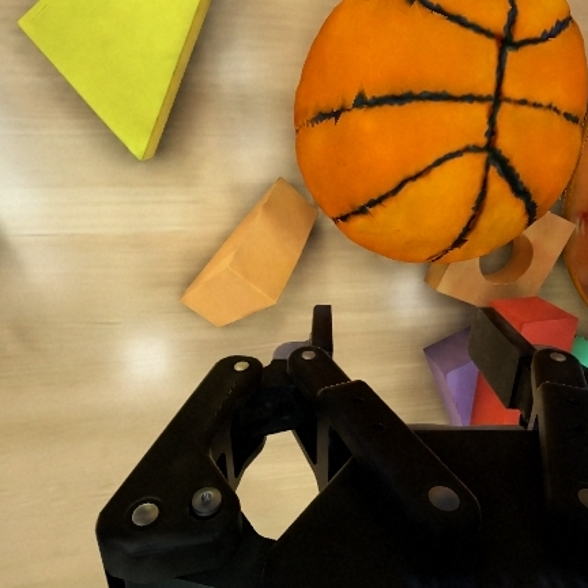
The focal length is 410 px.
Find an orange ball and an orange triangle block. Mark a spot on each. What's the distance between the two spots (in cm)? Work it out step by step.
Orange ball: pixel (472, 80), depth ≈ 15.1 cm
Orange triangle block: pixel (218, 291), depth ≈ 23.9 cm
Offset in the image plane ≈ 13.8 cm
Depth offset = 23.9 − 15.1 = 8.8 cm
Distance = √(offset in the image plane² + depth offset²) = √(13.8² + 8.8²) = 16.4 cm
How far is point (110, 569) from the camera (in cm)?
6.7
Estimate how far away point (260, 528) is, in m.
0.359
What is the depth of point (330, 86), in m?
0.167
